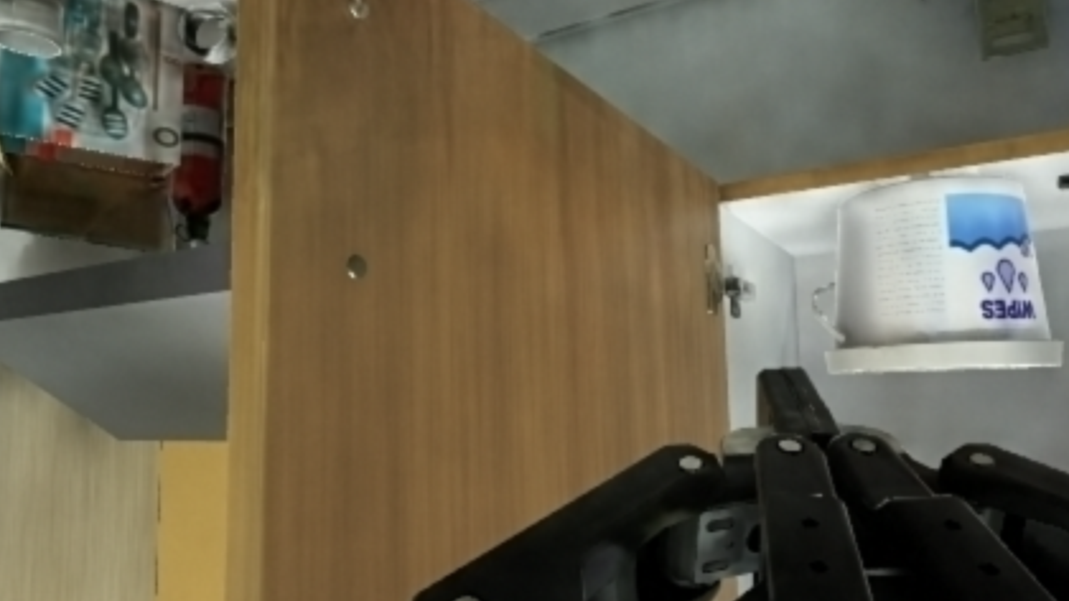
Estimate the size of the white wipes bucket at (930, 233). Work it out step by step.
Physical size ≈ 13.6 cm
Opposite edges: (924, 178), (932, 340)
Size in the image = √((932 - 924)² + (340 - 178)²) = 162 px
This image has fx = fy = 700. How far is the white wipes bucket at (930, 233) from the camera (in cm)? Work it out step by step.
Distance = focal length · physical size / size in the image = 700 · 13.6 / 162 = 58.8 cm
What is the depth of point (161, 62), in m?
1.184
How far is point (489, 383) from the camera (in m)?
0.322
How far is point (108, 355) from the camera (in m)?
0.702
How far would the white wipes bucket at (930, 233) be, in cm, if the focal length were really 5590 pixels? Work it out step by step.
Distance = focal length · physical size / size in the image = 5590 · 13.6 / 162 = 469.3 cm
